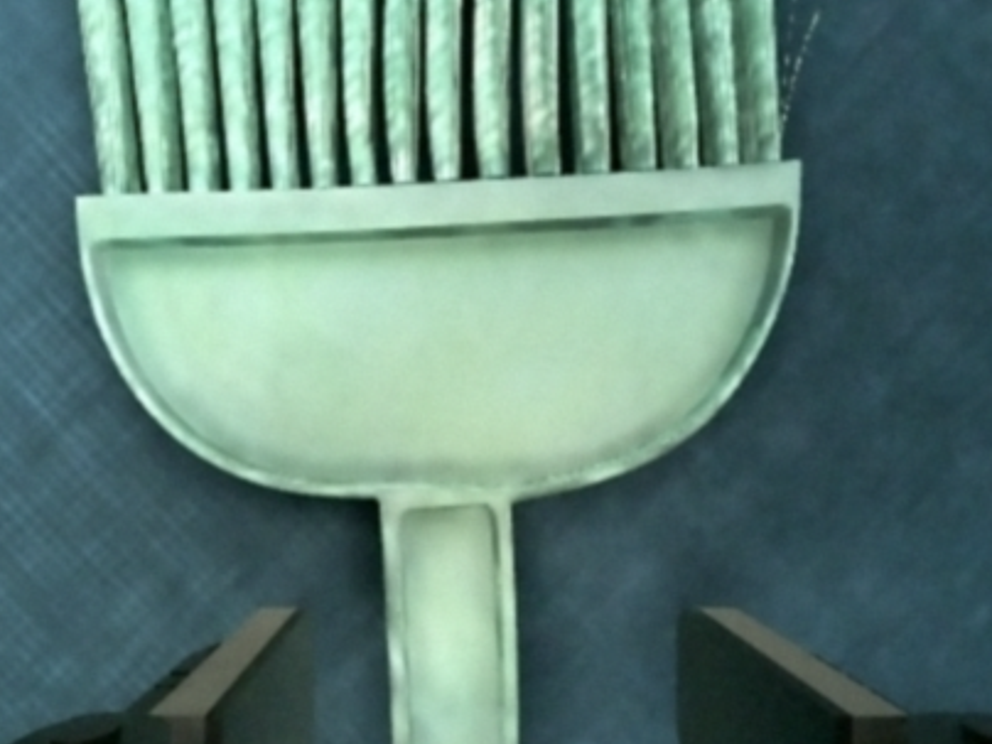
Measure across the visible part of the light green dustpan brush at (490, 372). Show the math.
True size ~ 10.5 cm
Endpoints: (132, 390), (753, 360)
Size in pixels = sqrt((753 - 132)**2 + (390 - 360)**2) = 622 px
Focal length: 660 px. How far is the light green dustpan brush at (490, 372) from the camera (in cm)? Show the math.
Depth = focal length * true size / size in pixels = 660 * 10.5 / 622 = 11.1 cm
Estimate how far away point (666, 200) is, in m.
0.108
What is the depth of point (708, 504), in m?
0.118
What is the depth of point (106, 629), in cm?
12.0
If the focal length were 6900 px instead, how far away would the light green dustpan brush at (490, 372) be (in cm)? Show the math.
Depth = focal length * true size / size in pixels = 6900 * 10.5 / 622 = 116.5 cm
